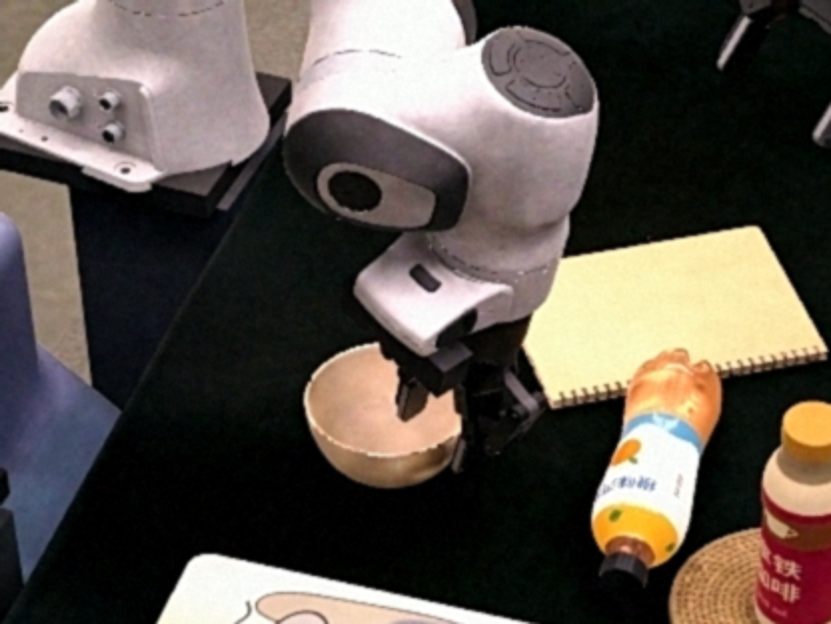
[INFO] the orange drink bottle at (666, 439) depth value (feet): 6
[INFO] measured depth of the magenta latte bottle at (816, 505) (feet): 5
